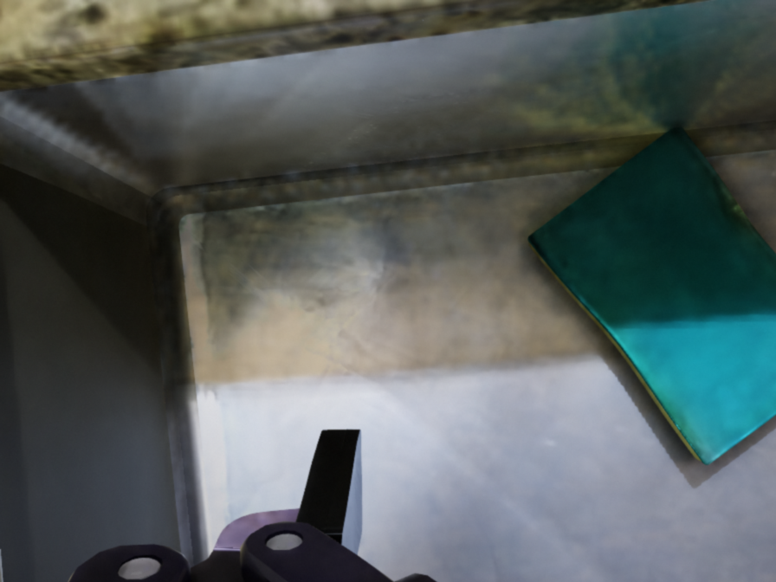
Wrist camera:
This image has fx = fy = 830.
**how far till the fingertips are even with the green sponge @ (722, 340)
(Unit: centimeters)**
14.8

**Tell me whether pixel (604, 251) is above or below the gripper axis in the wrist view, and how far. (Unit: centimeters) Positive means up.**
0.8

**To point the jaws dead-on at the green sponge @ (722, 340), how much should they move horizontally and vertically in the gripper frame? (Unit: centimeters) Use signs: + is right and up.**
8.5, -2.5

